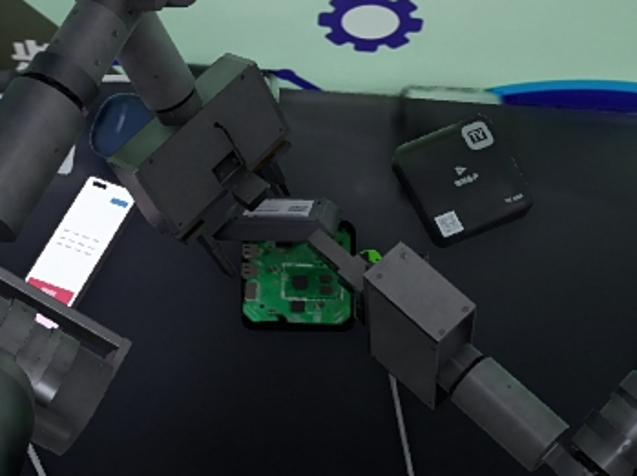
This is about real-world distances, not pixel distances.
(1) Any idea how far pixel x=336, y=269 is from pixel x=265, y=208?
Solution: About 0.103 meters.
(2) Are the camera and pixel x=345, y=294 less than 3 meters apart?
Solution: yes
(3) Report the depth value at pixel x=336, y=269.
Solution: 1.004 meters, roughly.
